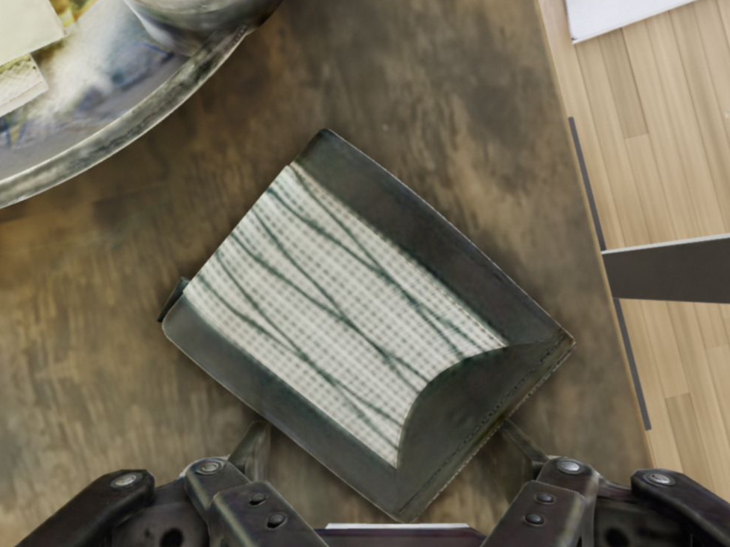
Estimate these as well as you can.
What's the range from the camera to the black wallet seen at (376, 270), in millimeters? Maybe 129 millimeters.
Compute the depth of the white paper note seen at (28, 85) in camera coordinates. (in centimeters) Its depth is about 14.0 centimeters.
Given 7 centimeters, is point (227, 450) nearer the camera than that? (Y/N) N.
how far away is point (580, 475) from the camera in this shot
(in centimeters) It's about 10.1 centimeters away.
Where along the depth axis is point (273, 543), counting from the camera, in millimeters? It's roughly 68 millimeters from the lens.
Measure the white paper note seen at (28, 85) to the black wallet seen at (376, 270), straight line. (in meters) I get 0.134 meters.
